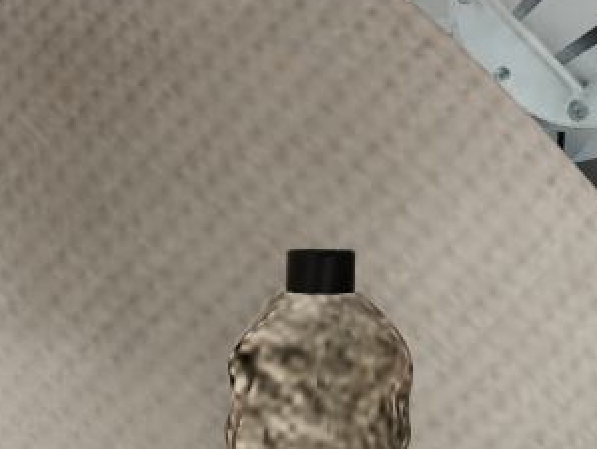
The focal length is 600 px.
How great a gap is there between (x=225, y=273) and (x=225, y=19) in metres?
0.097

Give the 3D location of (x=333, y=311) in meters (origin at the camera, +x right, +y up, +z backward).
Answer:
(0.007, -0.017, -0.116)

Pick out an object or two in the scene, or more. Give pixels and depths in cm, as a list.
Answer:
- mottled brown cylinder (329,427): 10.4 cm

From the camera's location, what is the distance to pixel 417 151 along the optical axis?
21.8cm

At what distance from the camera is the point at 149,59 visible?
223 millimetres

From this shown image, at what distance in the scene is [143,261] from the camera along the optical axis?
0.732 ft

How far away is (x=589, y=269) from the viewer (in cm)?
21.4

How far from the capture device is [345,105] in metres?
0.219

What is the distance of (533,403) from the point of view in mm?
215

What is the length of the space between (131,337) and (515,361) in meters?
0.149

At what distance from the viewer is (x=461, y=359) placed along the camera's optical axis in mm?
217

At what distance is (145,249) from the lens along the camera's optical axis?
8.78 inches

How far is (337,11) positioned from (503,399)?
162mm

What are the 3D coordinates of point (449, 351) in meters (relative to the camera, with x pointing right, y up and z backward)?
(0.057, -0.047, -0.217)
